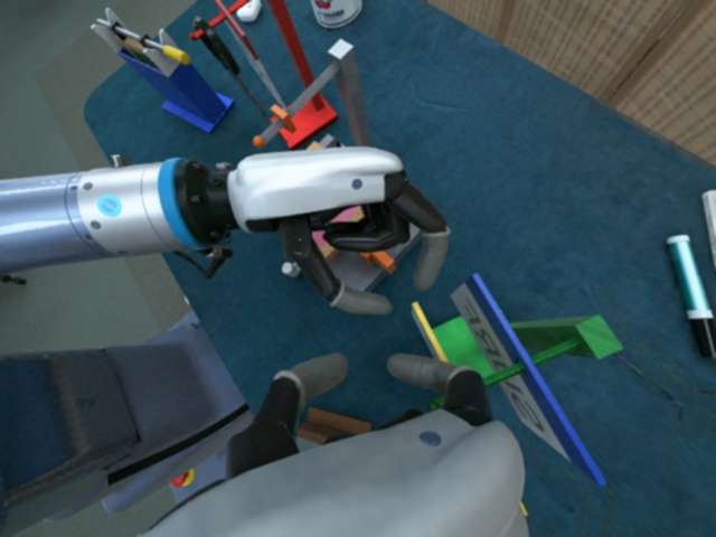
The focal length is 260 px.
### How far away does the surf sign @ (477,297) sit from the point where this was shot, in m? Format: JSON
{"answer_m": 0.195}

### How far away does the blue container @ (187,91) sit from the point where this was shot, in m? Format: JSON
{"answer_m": 0.463}

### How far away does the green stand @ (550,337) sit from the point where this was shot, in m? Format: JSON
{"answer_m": 0.200}

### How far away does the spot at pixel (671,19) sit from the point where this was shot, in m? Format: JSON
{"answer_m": 0.603}

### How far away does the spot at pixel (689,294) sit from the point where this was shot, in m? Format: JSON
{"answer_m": 0.308}

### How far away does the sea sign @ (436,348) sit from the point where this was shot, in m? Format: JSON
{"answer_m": 0.176}

